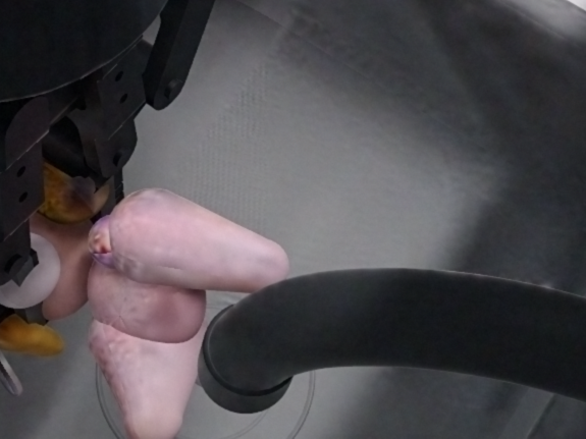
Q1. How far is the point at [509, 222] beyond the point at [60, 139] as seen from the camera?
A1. By about 118mm.

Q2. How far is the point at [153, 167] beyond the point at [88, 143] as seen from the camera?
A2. By about 126mm.

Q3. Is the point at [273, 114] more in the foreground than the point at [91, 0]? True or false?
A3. false

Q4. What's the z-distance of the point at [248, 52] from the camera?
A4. The camera is 539mm from the point at [248, 52].

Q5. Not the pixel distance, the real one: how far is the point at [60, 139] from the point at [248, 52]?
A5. My estimate is 139mm.

